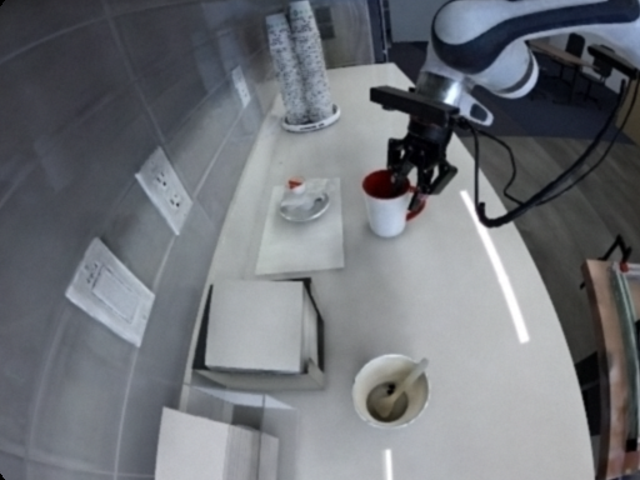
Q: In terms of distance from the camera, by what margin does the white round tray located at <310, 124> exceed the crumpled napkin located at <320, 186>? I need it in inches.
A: 12
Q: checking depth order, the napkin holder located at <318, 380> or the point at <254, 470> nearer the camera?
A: point at <254, 470>
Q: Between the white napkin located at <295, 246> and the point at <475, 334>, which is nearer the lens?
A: point at <475, 334>
